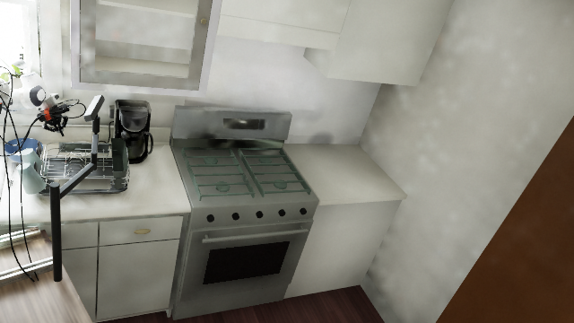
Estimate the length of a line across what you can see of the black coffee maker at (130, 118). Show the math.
Actual span ≈ 18.6 cm
Edge pixels: (114, 118), (150, 119)
Span in pixels = √((150 - 114)² + (119 - 118)²) = 36 px
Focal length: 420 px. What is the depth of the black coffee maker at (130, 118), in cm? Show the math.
Depth = focal length · actual span / span in pixels = 420 · 18.6 / 36 = 217.0 cm
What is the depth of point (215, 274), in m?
2.425
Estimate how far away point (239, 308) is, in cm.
275.2
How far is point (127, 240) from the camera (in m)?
2.095
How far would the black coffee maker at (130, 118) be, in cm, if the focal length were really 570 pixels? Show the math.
Depth = focal length · actual span / span in pixels = 570 · 18.6 / 36 = 294.5 cm
